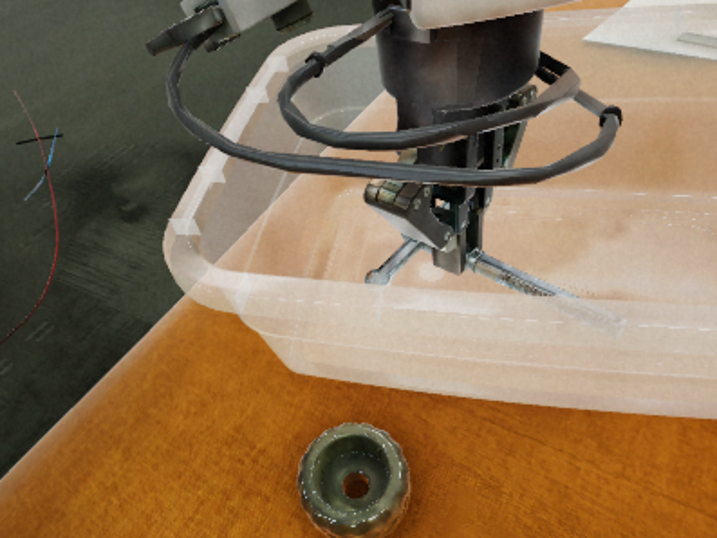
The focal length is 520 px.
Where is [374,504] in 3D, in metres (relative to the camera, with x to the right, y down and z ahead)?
(0.008, 0.119, 0.259)

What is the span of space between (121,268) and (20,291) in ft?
0.802

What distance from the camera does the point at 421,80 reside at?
23.0cm

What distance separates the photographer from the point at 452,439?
31.1 centimetres

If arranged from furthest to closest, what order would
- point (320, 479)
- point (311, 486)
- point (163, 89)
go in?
point (163, 89) > point (320, 479) > point (311, 486)

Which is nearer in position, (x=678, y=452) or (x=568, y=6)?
(x=678, y=452)

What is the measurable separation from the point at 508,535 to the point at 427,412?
0.268 feet

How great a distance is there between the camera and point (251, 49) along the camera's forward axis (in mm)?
1985

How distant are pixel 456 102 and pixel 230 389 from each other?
240mm

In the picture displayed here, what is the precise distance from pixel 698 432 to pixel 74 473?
38.7 centimetres

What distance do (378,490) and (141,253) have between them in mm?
1080

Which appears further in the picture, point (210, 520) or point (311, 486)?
point (210, 520)

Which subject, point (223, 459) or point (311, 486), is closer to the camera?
point (311, 486)

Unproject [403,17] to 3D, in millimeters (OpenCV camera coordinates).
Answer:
(18, -100, 213)

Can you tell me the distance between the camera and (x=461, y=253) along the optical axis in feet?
1.067

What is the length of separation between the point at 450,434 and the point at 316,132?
0.220 meters

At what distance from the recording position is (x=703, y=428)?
30.1 cm

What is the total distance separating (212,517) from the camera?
297 mm

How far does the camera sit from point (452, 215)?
298 mm

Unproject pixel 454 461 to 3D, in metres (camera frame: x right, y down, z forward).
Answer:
(0.056, 0.113, 0.302)

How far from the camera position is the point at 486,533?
27.3cm

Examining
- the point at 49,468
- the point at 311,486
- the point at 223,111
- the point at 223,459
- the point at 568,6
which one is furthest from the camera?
the point at 223,111

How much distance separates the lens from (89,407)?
0.393 meters
